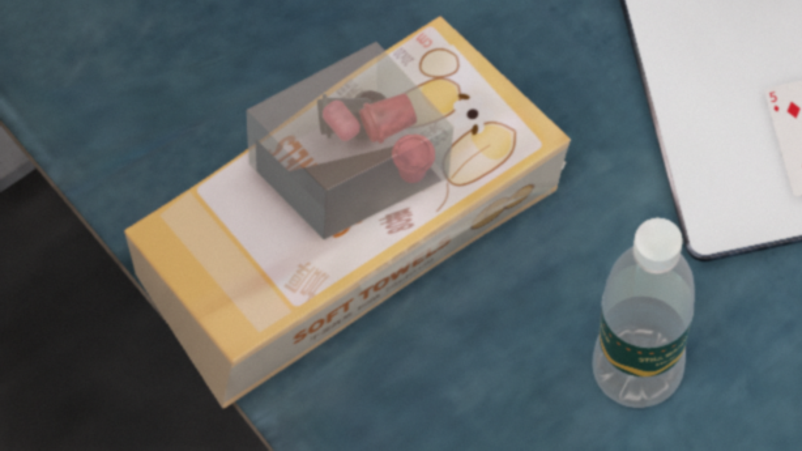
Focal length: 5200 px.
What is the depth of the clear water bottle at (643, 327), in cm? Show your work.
Real size ≈ 5.9 cm
Opposite edges: (600, 321), (688, 335)
Size in the image = √((688 - 600)² + (335 - 321)²) = 89 px
Depth = focal length · real size / size in the image = 5200 · 5.9 / 89 = 344.7 cm
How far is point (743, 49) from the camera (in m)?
3.68
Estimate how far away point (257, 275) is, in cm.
351.0
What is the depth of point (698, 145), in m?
3.65
